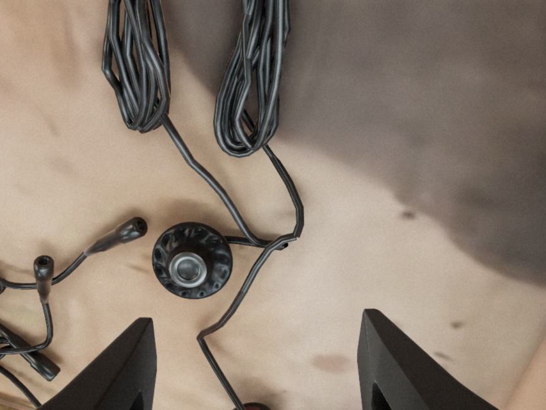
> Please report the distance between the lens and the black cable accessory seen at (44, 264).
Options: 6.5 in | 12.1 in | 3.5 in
12.1 in
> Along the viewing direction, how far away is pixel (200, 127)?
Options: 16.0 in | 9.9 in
9.9 in
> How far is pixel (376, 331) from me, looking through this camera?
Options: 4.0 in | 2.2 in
4.0 in
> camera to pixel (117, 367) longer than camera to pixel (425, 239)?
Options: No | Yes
No
